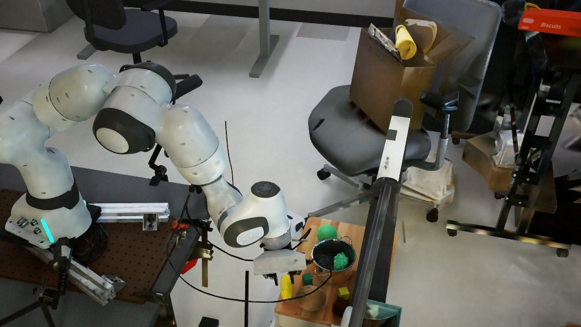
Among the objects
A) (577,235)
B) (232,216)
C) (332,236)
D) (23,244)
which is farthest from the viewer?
(577,235)

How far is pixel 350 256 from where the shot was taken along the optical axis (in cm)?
161.7

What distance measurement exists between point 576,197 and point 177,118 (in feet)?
7.041

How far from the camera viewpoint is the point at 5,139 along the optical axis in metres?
1.162

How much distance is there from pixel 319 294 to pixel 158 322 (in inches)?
16.97

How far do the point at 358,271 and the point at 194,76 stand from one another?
0.747 metres

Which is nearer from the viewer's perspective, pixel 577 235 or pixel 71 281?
pixel 71 281

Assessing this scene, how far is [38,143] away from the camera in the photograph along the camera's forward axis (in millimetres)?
1235

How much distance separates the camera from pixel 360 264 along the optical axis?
1301 mm

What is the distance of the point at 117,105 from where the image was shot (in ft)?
3.424

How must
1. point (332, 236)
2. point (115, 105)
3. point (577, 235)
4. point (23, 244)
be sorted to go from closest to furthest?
point (115, 105)
point (23, 244)
point (332, 236)
point (577, 235)

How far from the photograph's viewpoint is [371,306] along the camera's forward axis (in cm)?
132.3

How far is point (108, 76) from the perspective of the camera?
1093 mm

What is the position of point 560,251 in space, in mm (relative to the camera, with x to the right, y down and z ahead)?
(1200, 391, 2399)

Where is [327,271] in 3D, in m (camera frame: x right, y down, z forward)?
(0.104, 0.306, 1.540)

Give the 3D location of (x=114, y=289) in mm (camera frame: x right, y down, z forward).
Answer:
(-436, 313, 1341)

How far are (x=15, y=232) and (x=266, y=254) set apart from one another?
2.200ft

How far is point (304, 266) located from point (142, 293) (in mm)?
405

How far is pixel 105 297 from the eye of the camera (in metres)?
1.313

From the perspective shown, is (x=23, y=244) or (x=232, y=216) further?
(x=23, y=244)

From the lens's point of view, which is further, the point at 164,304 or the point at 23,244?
the point at 23,244

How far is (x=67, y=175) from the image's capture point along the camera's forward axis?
53.24 inches

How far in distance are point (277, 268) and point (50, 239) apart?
59.3 centimetres
